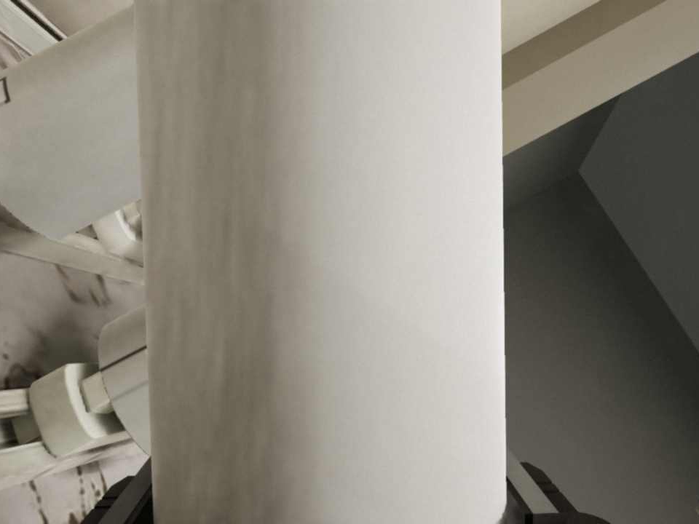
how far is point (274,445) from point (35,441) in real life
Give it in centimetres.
19.5 cm.
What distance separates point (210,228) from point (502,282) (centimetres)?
5.6 cm.
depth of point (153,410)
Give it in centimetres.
10.3 cm.
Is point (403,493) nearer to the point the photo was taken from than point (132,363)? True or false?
True.
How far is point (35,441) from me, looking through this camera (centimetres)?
23.2 cm.
